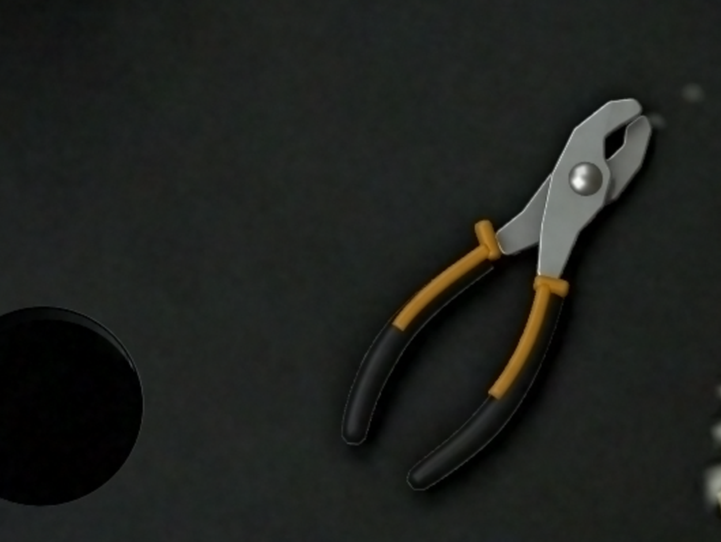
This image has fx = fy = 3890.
i need the depth for pixel (612, 109)
(A) 4.30 m
(B) 2.38 m
(C) 7.78 m
(D) 1.31 m
-> D
Estimate the distance that separates pixel (15, 349) and pixel (423, 22).
(A) 0.20 m
(B) 0.06 m
(C) 0.03 m
(D) 0.11 m
-> A
the depth at the pliers at (565, 207)?
(A) 2.11 m
(B) 1.31 m
-> B
How far off is pixel (596, 279) from whoever took this picture?
(A) 0.63 m
(B) 1.31 m
-> B
Distance, pixel (596, 279) to the pliers at (565, 207)?
-> 0.03 m
What depth would a depth sensor at the camera report for pixel (614, 33)?
(A) 2.85 m
(B) 6.12 m
(C) 1.33 m
-> C
